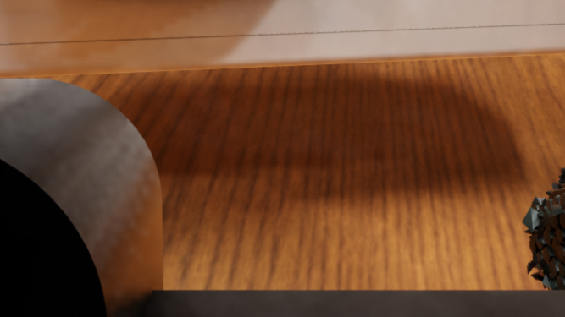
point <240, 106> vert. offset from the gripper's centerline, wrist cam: 2 mm up
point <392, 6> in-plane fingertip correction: 32 mm to the right; 35 mm up
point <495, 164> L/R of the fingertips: Right
